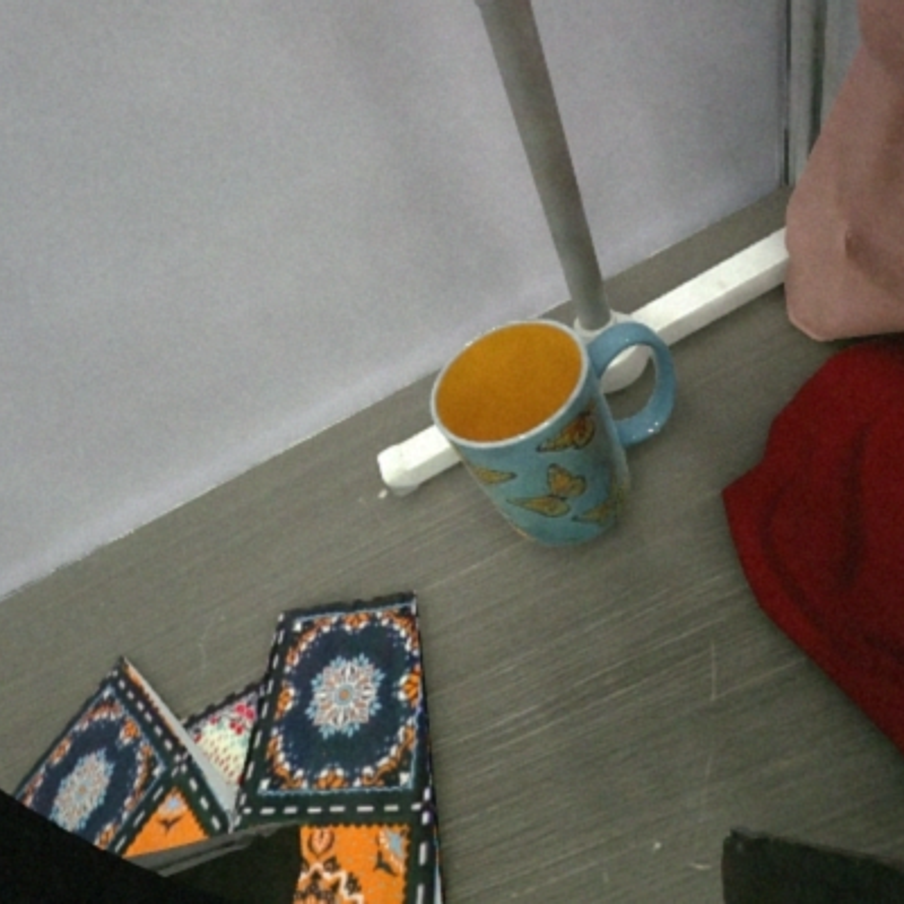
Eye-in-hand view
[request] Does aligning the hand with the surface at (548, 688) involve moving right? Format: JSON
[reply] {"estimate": true}
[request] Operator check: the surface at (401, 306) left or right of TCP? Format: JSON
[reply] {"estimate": "left"}
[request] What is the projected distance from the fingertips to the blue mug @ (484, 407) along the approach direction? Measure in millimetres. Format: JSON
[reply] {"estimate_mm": 255}
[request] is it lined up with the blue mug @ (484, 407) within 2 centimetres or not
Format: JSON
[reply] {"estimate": false}
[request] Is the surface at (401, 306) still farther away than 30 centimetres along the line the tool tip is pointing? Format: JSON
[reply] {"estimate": true}
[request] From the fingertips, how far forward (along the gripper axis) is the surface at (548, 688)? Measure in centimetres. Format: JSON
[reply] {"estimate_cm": 17.8}
